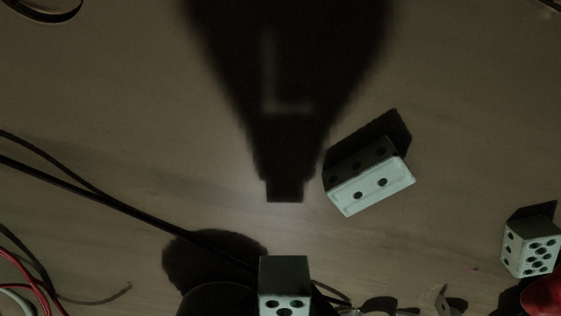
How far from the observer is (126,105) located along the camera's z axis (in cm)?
11.9

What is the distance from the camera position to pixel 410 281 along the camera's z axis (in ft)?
0.62

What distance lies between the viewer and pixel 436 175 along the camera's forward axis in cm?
14.0

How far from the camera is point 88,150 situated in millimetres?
132

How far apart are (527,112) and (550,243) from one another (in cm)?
8.3

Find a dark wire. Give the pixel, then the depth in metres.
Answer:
(145, 219), 0.153 metres

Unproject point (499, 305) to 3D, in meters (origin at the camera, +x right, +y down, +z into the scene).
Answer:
(0.171, 0.115, 0.206)

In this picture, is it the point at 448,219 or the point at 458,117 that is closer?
the point at 458,117

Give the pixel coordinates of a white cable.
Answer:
(29, 312)

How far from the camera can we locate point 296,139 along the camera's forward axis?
0.13m

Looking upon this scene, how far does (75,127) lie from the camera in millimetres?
125

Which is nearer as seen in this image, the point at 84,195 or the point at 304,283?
the point at 304,283

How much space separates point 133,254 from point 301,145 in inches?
5.37

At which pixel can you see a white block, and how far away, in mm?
(531, 243), 146 mm

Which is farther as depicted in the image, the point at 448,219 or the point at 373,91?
the point at 448,219

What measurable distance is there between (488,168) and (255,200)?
12.4cm

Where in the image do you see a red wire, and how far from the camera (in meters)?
(56, 303), 0.198 meters

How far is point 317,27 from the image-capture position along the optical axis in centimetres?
10.2

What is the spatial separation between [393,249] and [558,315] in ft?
0.38

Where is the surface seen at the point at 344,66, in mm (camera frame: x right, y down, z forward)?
(26, -38, 109)

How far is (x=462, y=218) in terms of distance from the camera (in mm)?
156
